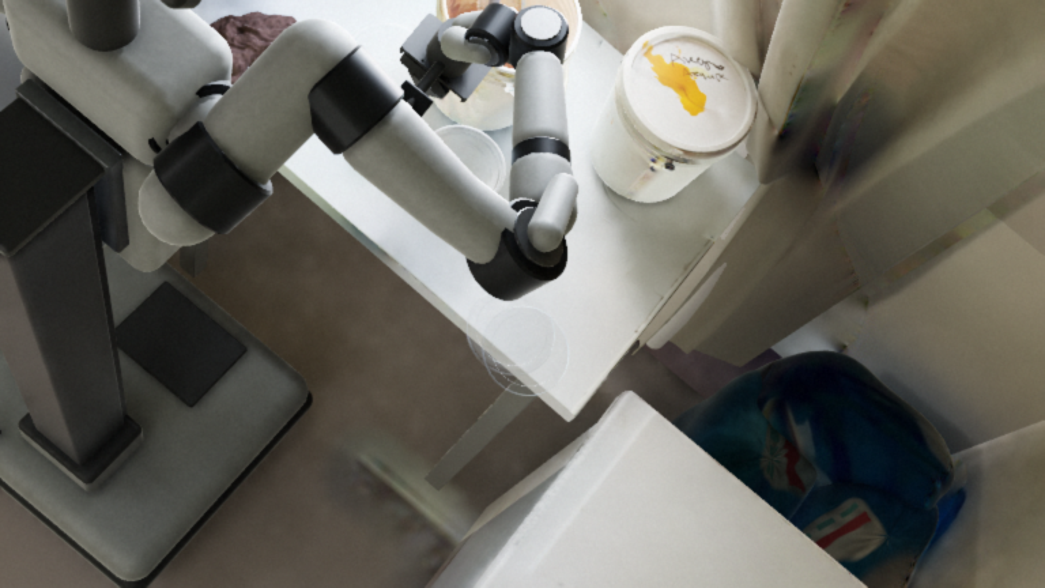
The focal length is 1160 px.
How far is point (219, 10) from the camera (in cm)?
165.0
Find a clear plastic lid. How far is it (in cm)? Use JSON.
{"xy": [535, 340], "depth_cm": 158.8}
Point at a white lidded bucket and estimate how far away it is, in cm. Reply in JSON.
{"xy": [638, 178], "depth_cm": 165.6}
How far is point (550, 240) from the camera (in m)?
1.114
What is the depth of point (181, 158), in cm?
104.0
